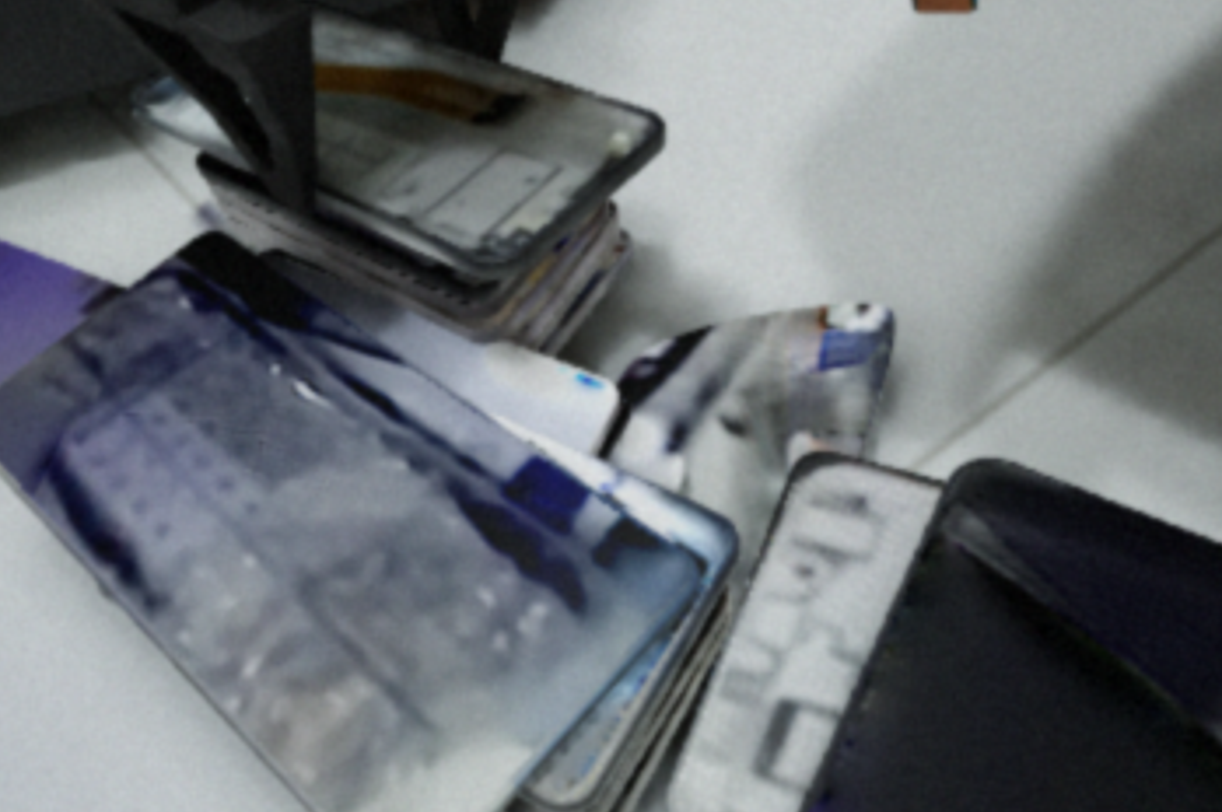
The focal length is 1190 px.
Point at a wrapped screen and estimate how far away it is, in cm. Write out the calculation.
Position in the image: (348, 586)
Edge pixels: (179, 667), (455, 392)
Size in pixels = √((455 − 179)² + (667 − 392)²) = 390 px
Physical size ≈ 8.7 cm
Distance from the camera = focal length × physical size / size in pixels = 1190 × 8.7 / 390 = 26.5 cm
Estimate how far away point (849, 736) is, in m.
0.17
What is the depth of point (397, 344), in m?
0.34
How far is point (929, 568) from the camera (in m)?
0.18
